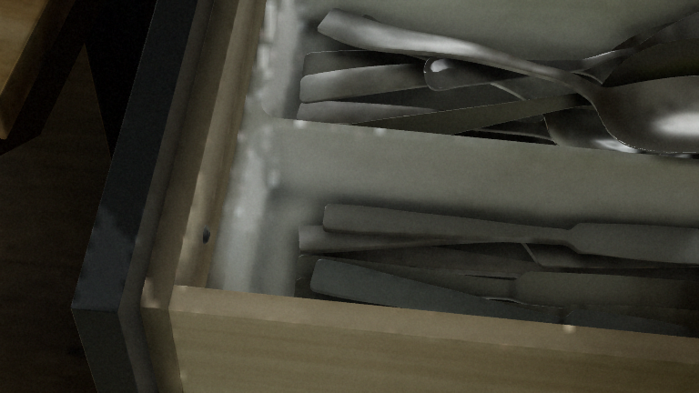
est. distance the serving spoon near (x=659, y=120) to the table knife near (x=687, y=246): 6.6 centimeters
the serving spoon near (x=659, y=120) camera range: 71.4 centimeters
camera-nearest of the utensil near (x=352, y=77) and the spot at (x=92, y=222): The utensil near (x=352, y=77)
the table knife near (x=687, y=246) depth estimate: 70.1 centimeters
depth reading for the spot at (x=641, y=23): 76.8 centimeters
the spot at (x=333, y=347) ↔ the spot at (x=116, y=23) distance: 48.7 centimeters
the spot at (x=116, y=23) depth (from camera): 101.5 centimeters
